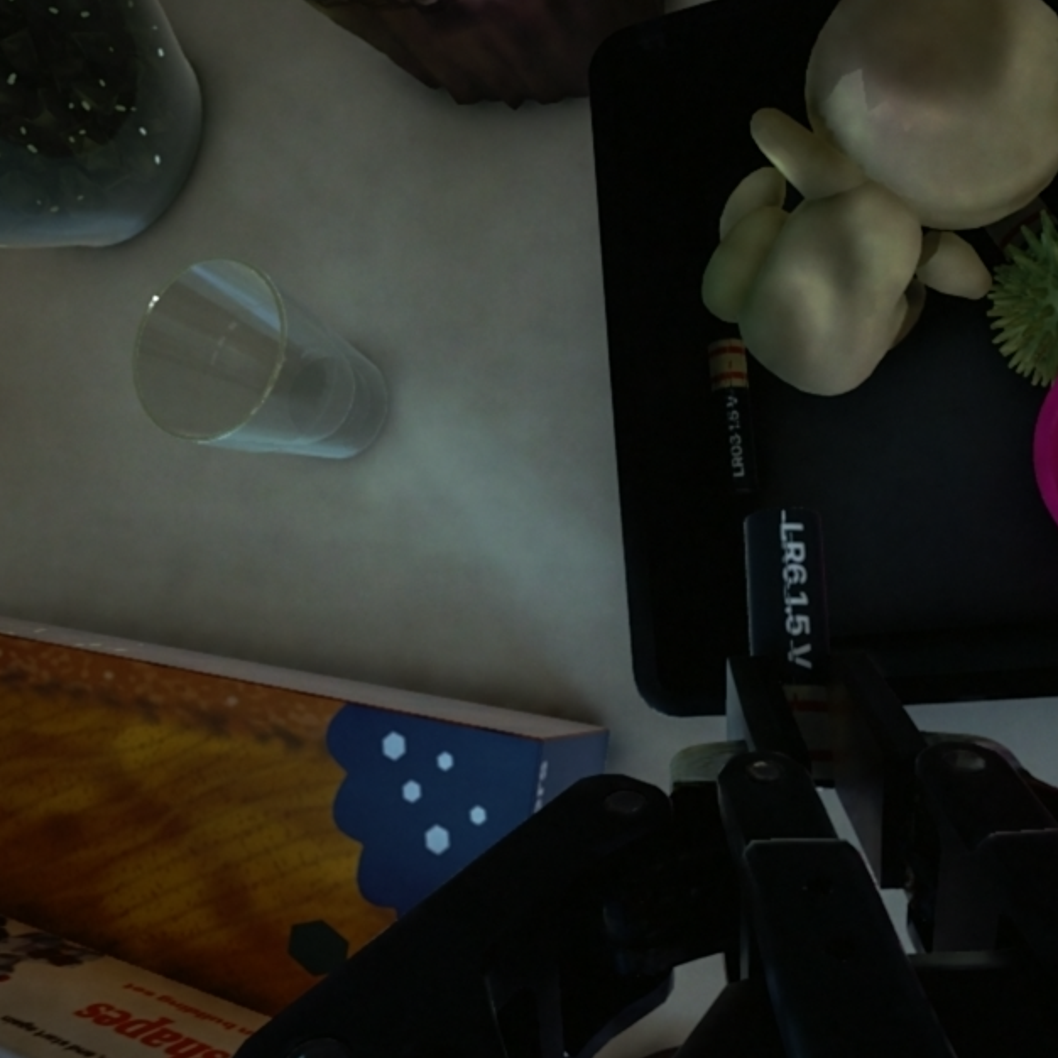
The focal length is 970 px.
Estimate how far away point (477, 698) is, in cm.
29.4
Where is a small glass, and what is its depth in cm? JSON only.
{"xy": [252, 340], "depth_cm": 29.9}
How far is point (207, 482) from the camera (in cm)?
34.0
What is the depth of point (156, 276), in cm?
35.8
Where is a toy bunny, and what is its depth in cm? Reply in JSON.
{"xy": [974, 56], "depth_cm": 19.3}
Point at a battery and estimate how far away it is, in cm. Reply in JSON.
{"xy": [741, 443], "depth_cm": 26.1}
